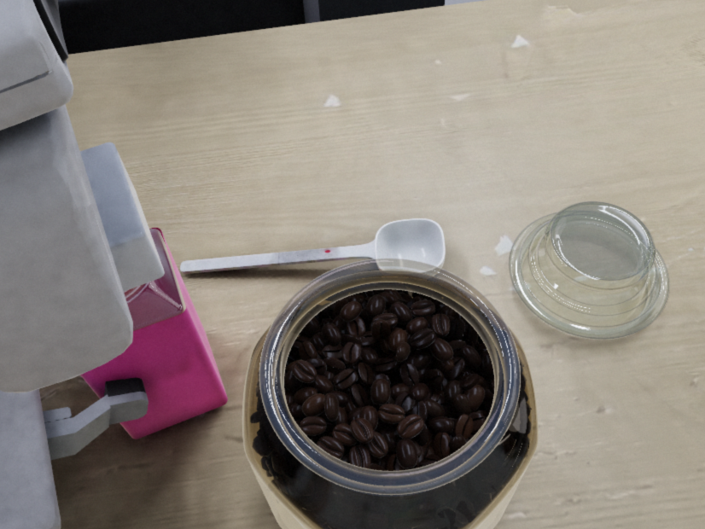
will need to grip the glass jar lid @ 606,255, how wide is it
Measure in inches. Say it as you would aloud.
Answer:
three inches
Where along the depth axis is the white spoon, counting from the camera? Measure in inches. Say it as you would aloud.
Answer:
seventeen inches
